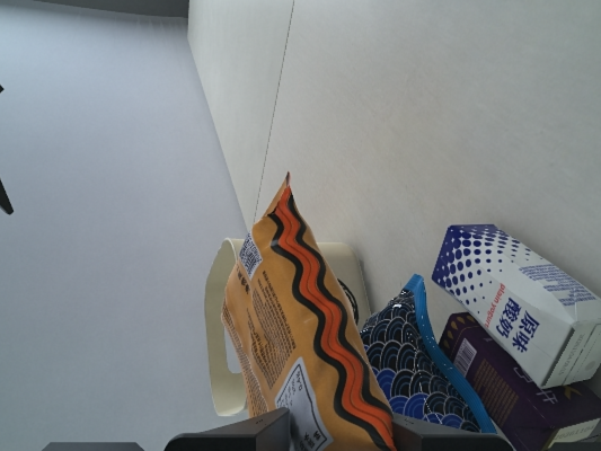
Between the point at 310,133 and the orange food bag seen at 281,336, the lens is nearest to the orange food bag seen at 281,336.
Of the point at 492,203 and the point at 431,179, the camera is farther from the point at 431,179.
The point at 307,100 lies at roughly 64.3 cm from the camera.
